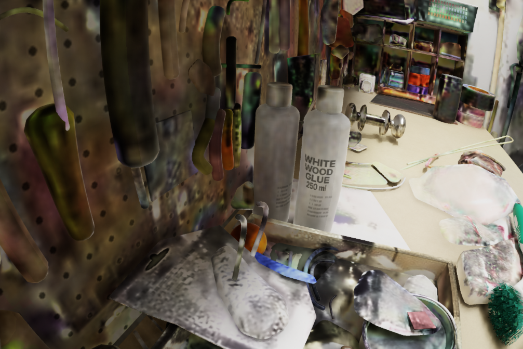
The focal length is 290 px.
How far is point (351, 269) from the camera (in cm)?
28.8
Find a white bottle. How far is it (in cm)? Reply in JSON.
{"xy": [326, 159], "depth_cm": 29.3}
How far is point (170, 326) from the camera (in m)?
0.197
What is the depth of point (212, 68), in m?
0.273
